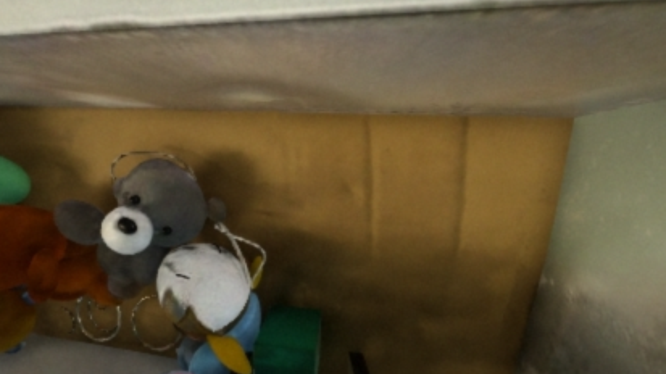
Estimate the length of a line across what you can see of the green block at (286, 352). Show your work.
Physical size: about 3.1 cm
Edge pixels: (253, 349), (319, 356)
Size in the image = sqrt((319 - 253)^2 + (356 - 349)^2) = 66 px
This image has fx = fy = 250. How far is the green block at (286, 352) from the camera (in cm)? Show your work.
Depth = focal length * physical size / size in the image = 250 * 3.1 / 66 = 11.7 cm
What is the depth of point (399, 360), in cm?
13.2
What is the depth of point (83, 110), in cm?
13.4
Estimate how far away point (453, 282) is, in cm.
11.5
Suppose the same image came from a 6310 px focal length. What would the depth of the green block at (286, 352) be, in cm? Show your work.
Depth = focal length * physical size / size in the image = 6310 * 3.1 / 66 = 296.4 cm
